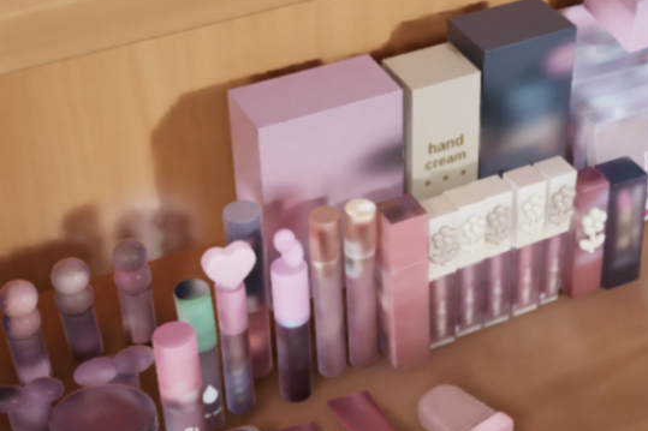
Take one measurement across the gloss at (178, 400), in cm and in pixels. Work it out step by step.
Physical size ≈ 2.0 cm
Endpoints: (162, 403), (203, 398)
Size in the image = √((203 - 162)² + (403 - 398)²) = 41 px
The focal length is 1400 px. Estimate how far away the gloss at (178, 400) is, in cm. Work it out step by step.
Distance from the camera = focal length · physical size / size in the image = 1400 · 2.0 / 41 = 68.3 cm
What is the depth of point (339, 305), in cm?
76.0
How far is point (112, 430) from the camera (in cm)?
69.8
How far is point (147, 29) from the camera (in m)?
0.431
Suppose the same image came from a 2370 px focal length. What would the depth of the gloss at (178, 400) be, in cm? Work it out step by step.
Distance from the camera = focal length · physical size / size in the image = 2370 · 2.0 / 41 = 115.6 cm
